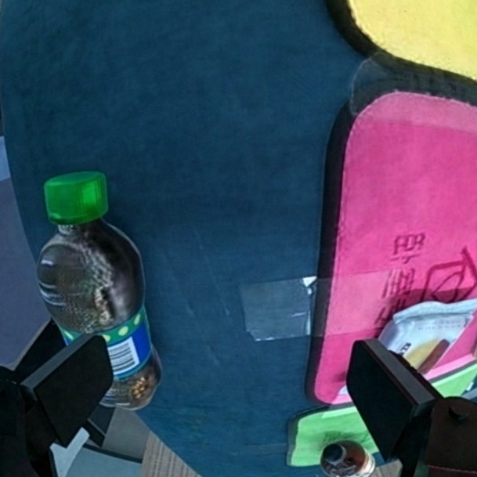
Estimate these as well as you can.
<question>What's the fingertip-to-target distance if the target is the dark brown tea bottle @ (349, 468)?
[A] 46.3 cm
[B] 32.7 cm
[C] 65.6 cm</question>
<answer>B</answer>
<question>Left/right offset of point (393, 279) with respect to the end effector?
[A] left: 10.5 cm
[B] right: 10.5 cm</question>
<answer>B</answer>
<question>Please estimate the fingertips' distance from point (330, 239).
[A] 8.7 cm
[B] 25.5 cm
[C] 43.5 cm
[D] 14.9 cm</question>
<answer>A</answer>
<question>Measured only along the gripper's pointing direction, how far away from the fingertips is point (393, 279)?
[A] 3.6 cm
[B] 6.8 cm
[C] 1.9 cm
[D] 1.0 cm</question>
<answer>B</answer>
